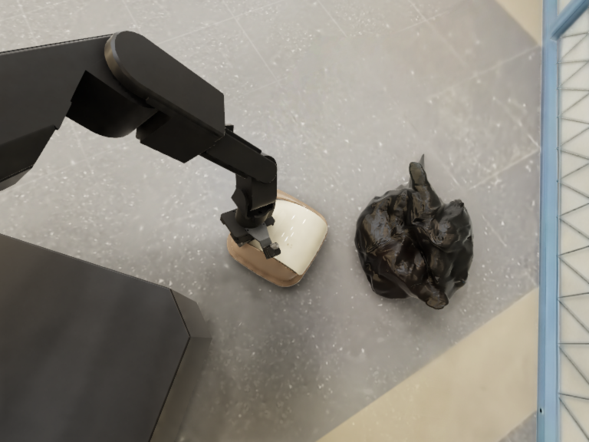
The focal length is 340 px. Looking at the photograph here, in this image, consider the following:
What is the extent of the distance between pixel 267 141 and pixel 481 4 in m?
0.949

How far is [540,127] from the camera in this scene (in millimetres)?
1033

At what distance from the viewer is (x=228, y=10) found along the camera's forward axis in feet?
3.660

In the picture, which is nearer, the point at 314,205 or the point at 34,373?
the point at 34,373

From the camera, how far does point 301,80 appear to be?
1037mm

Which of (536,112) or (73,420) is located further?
(536,112)

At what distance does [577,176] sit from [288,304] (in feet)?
2.683

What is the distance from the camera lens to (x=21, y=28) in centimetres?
103.6

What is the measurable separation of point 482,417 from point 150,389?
0.705m

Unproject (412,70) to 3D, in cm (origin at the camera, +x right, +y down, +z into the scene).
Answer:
(37.7, -48.0, 108.0)

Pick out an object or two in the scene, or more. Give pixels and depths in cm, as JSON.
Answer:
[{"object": "full black garbage bag", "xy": [398, 239], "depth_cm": 74.7}]

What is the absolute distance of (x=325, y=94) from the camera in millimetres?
1027

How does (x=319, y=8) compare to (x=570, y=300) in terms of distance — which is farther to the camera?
(x=319, y=8)

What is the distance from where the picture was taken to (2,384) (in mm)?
508

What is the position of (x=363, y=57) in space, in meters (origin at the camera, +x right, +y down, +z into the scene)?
(0.220, -0.524, 1.085)

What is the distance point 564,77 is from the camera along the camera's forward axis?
104.9cm

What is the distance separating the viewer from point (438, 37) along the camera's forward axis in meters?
1.135

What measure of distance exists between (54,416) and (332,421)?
0.516 metres
